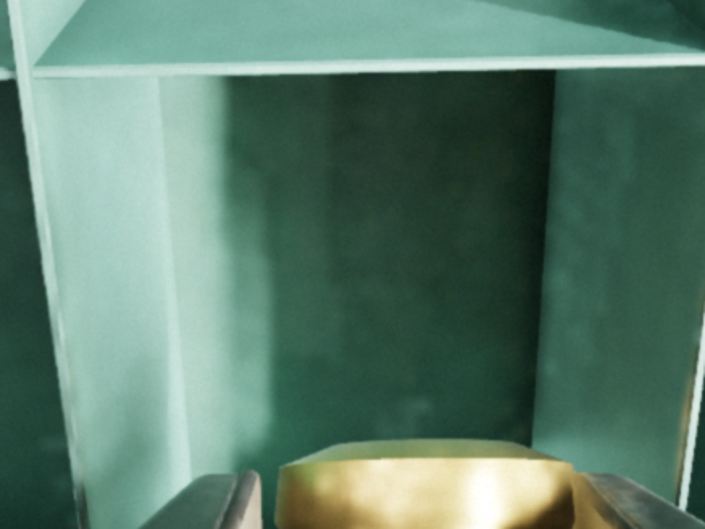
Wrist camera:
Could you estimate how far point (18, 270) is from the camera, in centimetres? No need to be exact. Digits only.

18

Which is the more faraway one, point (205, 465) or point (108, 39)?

point (205, 465)

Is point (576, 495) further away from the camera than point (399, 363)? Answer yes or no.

no

